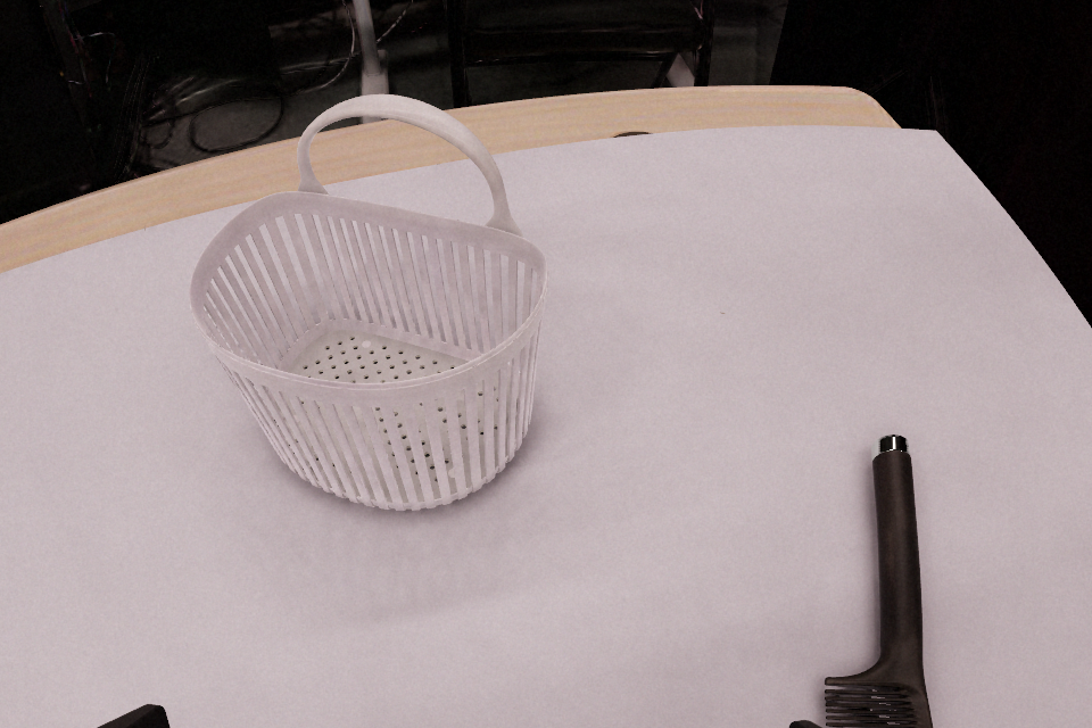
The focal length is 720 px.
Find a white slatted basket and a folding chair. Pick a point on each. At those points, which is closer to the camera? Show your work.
White slatted basket: at (353, 420), depth ≈ 24.3 cm
Folding chair: at (506, 8), depth ≈ 98.4 cm
Compare the depths: 24.3 < 98.4
Closer to the camera: white slatted basket
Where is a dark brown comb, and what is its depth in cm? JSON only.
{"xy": [896, 549], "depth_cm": 26.8}
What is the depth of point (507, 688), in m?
0.270
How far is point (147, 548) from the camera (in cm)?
30.5
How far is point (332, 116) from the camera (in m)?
0.238
